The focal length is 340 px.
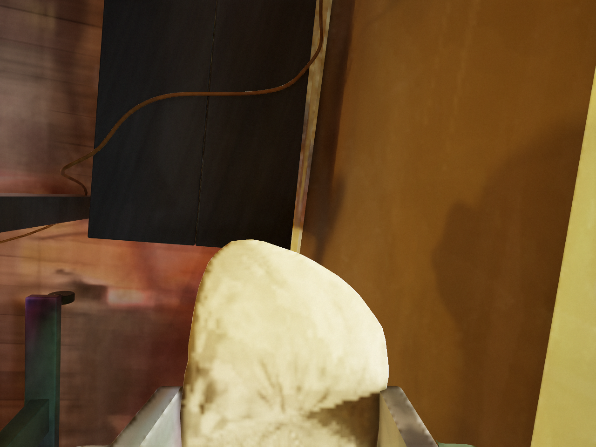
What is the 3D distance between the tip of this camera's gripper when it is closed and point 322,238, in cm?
68.8

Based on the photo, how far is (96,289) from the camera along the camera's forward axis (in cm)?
99.8

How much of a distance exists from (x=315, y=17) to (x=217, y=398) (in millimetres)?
1173

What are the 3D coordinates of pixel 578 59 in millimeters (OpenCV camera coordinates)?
(199, -116, 241)

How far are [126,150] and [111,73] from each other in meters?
0.13

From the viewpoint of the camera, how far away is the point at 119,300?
3.324 feet

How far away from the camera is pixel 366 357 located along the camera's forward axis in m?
0.10

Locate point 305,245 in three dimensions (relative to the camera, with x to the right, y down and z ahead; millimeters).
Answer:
(22, 62, 955)

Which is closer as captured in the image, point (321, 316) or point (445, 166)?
point (321, 316)

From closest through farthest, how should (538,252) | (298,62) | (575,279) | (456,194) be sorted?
1. (575,279)
2. (538,252)
3. (456,194)
4. (298,62)

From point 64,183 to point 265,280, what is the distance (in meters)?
1.08

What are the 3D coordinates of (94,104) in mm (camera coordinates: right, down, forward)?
(-574, -336, 960)

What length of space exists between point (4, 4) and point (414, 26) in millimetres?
1070

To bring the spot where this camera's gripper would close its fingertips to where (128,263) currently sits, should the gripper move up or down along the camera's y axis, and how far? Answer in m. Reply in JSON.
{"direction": "down", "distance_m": 0.058}

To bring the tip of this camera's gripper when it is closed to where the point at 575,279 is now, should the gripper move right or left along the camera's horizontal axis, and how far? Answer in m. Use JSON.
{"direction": "right", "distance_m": 0.172}

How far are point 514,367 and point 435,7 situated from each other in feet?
1.39

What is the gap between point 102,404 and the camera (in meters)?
1.03

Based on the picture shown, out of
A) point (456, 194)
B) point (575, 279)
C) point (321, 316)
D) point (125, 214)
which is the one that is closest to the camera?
point (321, 316)

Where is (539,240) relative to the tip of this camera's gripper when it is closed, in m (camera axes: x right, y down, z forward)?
(0.187, -0.050, 0.138)

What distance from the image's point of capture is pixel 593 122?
0.20 meters

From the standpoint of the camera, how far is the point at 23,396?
0.98m

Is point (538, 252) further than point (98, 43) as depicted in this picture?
No

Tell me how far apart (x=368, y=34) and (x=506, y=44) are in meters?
0.41

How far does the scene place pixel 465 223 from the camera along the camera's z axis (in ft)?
1.10

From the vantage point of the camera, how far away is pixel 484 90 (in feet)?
1.08

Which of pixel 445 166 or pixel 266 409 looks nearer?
pixel 266 409

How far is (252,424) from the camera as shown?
10.4cm
